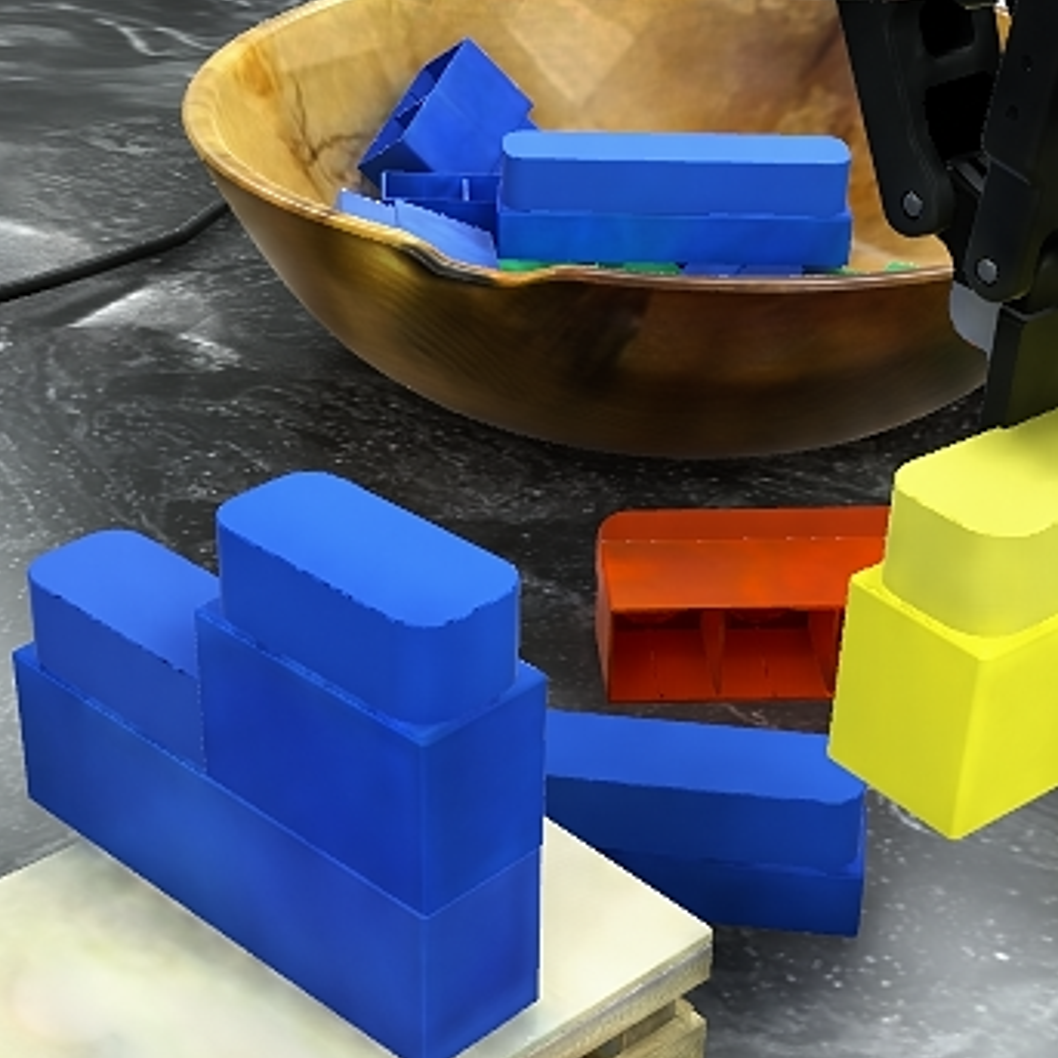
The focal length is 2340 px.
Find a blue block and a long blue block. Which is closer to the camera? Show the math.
Blue block: at (195, 834), depth ≈ 46.7 cm
Long blue block: at (686, 211), depth ≈ 83.2 cm
Depths: 46.7 < 83.2
Closer: blue block
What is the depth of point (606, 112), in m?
0.98
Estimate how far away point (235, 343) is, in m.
0.86
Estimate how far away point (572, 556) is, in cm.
72.9
